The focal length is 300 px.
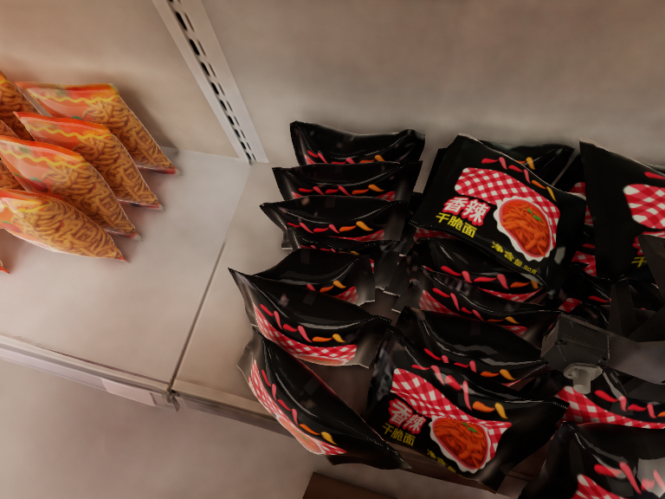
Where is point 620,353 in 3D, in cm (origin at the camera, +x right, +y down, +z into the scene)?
(17.2, 6.2, 17.6)

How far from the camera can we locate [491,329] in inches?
10.52

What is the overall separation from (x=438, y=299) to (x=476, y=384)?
80mm

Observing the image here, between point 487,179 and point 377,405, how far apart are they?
25.8 centimetres

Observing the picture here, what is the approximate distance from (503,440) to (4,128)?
683mm

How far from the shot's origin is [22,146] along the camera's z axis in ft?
1.140

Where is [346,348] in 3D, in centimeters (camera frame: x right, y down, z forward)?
(1.4, 9.8, 29.2)

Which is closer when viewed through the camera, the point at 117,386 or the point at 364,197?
the point at 364,197

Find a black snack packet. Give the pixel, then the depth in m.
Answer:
(309, 393), 0.265 m

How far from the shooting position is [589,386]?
16.4 centimetres

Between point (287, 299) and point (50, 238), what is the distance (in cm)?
31.0

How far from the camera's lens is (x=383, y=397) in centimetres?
30.5

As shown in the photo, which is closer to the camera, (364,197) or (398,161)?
(364,197)

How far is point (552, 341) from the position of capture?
0.592 ft

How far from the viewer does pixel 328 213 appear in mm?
316

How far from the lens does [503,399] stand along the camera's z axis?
10.08 inches

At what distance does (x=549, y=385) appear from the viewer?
0.932 feet

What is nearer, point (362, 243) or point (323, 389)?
point (323, 389)
